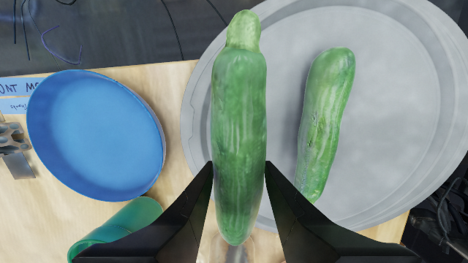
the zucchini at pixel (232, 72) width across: 1.6 inches
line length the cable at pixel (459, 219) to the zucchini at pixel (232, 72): 16.5 inches
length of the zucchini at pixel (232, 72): 6.7 inches
